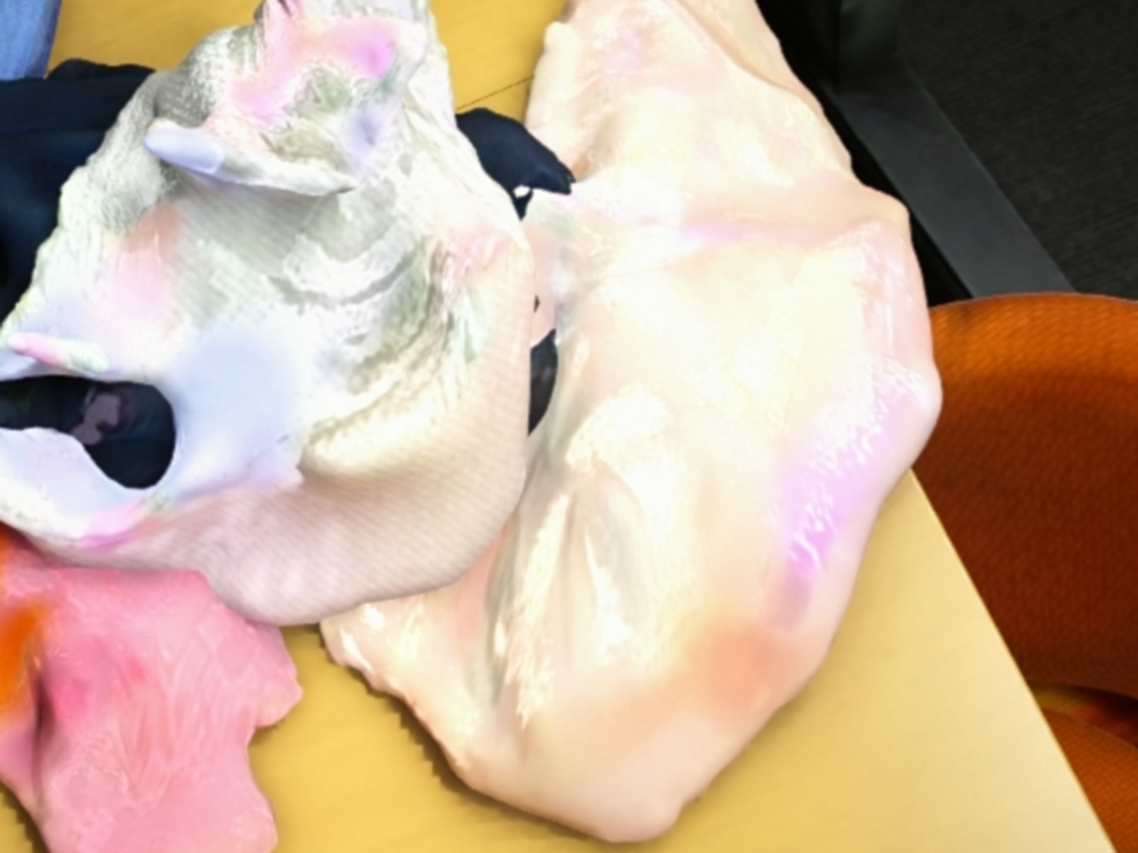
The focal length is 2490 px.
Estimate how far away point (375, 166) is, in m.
0.89
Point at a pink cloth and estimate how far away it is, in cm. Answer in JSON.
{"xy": [124, 656], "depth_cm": 91.1}
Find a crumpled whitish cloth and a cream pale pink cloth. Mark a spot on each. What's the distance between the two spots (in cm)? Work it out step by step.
Crumpled whitish cloth: at (349, 307), depth ~ 89.6 cm
Cream pale pink cloth: at (744, 503), depth ~ 88.1 cm
Offset in the image plane ~ 15.6 cm
Depth offset = 89.6 - 88.1 = 1.5 cm
Total distance = sqrt(offset in the image plane**2 + depth offset**2) = sqrt(15.6**2 + 1.5**2) = 15.7 cm
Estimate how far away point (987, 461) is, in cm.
106.4
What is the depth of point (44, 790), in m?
0.91
